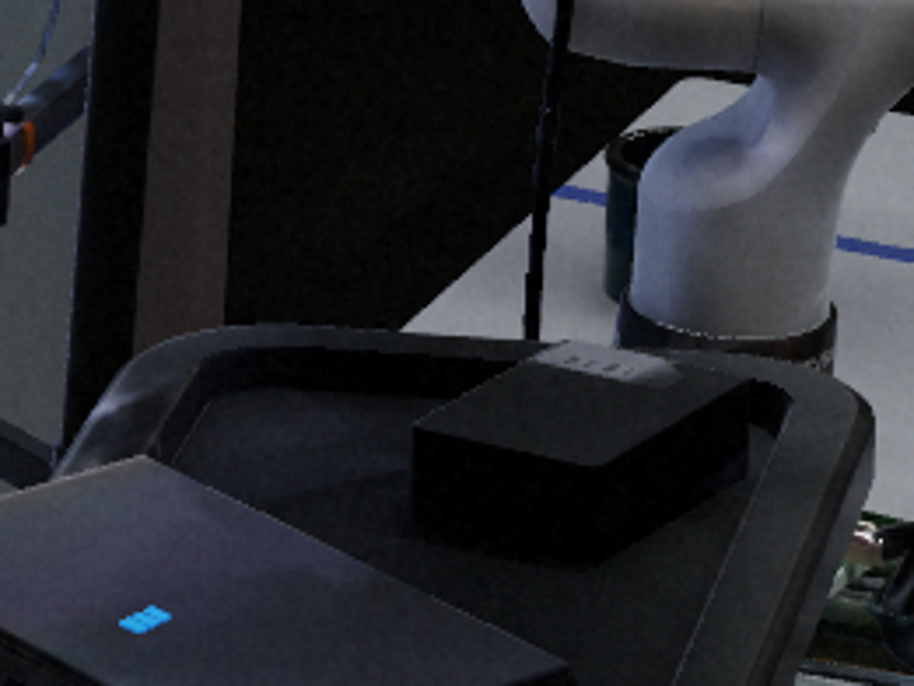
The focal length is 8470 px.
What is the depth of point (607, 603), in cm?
419.6
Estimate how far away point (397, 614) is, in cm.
411.3
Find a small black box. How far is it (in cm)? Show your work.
Location: (565, 467)
Endpoints: (420, 416), (731, 484)
Apparent span = sqrt((731 - 420)^2 + (484 - 416)^2) = 318 px
Actual span: about 16.9 cm
Depth = focal length * actual span / apparent span = 8470 * 16.9 / 318 = 450.1 cm
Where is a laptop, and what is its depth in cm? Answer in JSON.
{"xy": [110, 575], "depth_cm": 413.6}
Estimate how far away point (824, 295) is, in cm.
462.0
